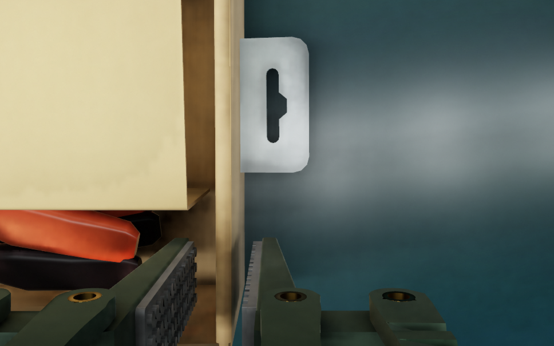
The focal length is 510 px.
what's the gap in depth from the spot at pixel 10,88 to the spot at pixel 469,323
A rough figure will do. Just about 7 centimeters.
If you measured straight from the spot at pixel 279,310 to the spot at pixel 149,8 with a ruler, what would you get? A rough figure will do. Approximately 11 centimeters.
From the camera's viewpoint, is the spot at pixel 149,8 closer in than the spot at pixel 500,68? Yes
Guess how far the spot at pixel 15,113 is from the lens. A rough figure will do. I'd say 16 centimeters.
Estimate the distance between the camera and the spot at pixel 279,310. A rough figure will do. 9 centimeters from the camera.
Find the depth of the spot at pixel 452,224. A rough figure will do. The camera is 22 centimeters from the spot at pixel 452,224.
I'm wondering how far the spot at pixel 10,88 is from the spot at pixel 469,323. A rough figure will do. It comes to 20 centimeters.
